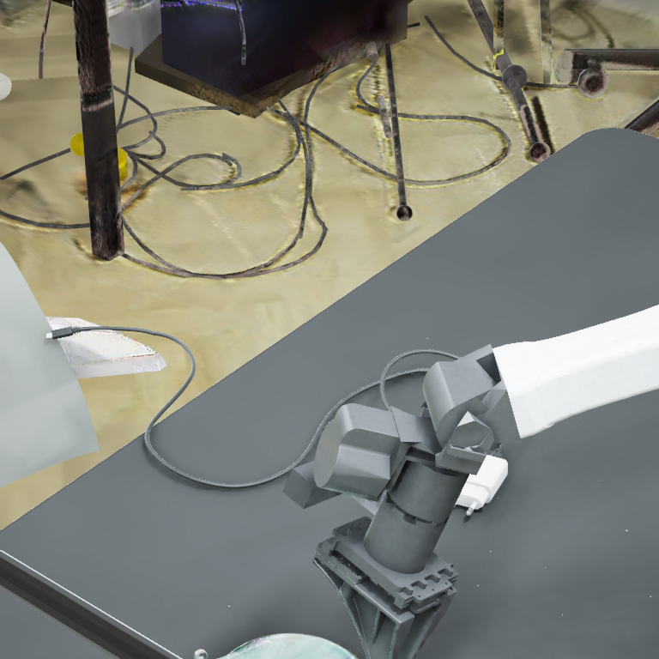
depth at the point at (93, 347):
2.62 m
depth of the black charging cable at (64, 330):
2.62 m
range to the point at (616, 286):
2.58 m
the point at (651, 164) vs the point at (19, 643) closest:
the point at (19, 643)
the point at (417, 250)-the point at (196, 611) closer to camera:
the point at (196, 611)
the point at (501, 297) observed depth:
2.57 m
